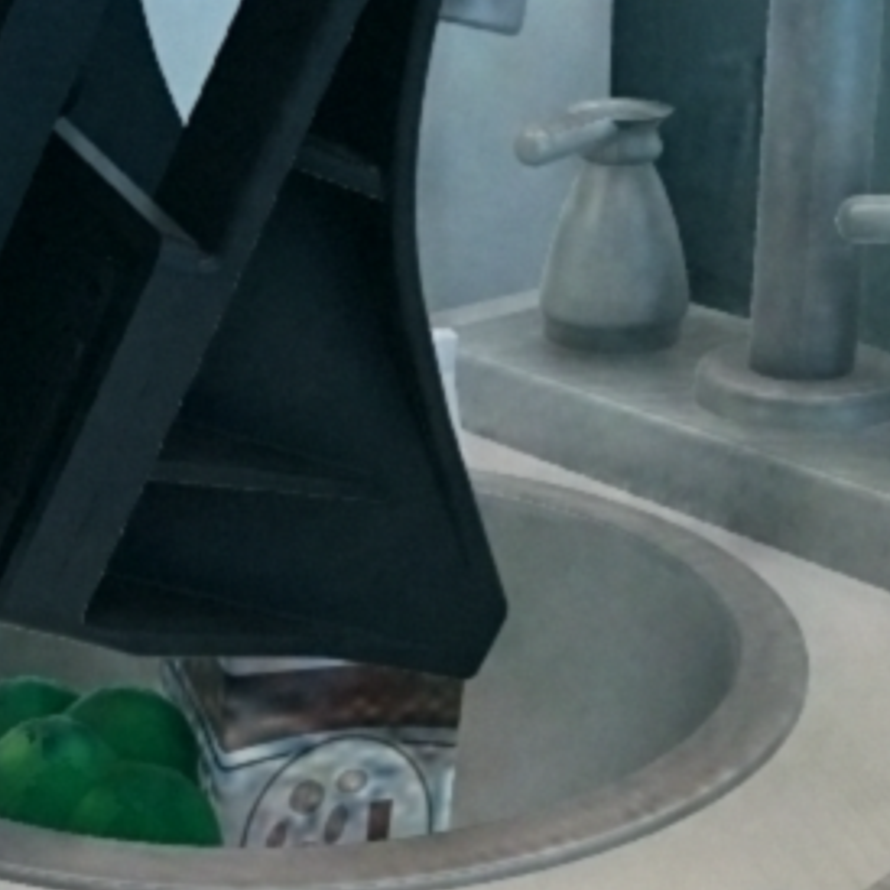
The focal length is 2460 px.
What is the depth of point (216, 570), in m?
0.31
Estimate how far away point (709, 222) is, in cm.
53.4
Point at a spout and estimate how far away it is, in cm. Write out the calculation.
Position in the image: (823, 115)
Endpoints: (760, 176), (870, 184)
Apparent size = sqrt((870 - 760)^2 + (184 - 176)^2) = 110 px
Actual size ≈ 1.8 cm
Depth = focal length * actual size / apparent size = 2460 * 1.8 / 110 = 40.3 cm
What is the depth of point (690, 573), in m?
0.39
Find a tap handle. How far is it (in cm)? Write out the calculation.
Position in the image: (592, 280)
Endpoints: (590, 101), (614, 353)
Apparent size = sqrt((614 - 590)^2 + (353 - 101)^2) = 253 px
Actual size ≈ 4.6 cm
Depth = focal length * actual size / apparent size = 2460 * 4.6 / 253 = 44.7 cm
